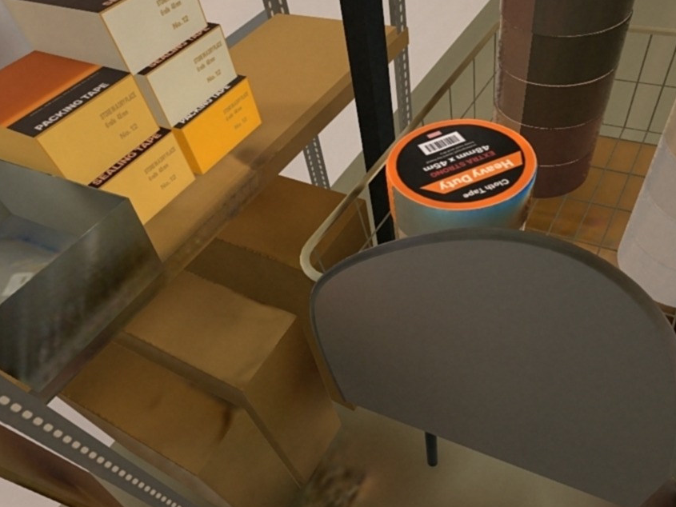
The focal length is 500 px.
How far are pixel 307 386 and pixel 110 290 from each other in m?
0.391

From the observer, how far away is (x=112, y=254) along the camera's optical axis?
0.595 meters

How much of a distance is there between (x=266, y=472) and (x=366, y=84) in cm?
66.2

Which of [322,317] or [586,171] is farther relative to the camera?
[586,171]

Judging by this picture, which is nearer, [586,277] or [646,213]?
[586,277]

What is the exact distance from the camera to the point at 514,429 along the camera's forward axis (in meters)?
0.400

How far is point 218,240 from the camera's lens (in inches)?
32.74

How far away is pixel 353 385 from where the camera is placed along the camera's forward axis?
51.4cm

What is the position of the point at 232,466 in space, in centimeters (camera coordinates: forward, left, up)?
(74.2, 15.9, -32.4)

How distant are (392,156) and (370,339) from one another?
0.157 m

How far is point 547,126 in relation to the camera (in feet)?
1.807

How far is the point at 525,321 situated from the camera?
29.6 cm

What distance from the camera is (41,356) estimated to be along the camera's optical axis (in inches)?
21.93

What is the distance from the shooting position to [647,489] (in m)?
0.357

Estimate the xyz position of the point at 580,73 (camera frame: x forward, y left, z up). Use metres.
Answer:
(0.504, -0.246, 0.180)

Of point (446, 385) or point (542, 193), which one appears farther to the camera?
point (542, 193)

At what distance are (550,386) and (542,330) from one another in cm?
6.2

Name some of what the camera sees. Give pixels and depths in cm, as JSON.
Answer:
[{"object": "grey metal bin", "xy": [20, 279], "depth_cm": 70.2}]
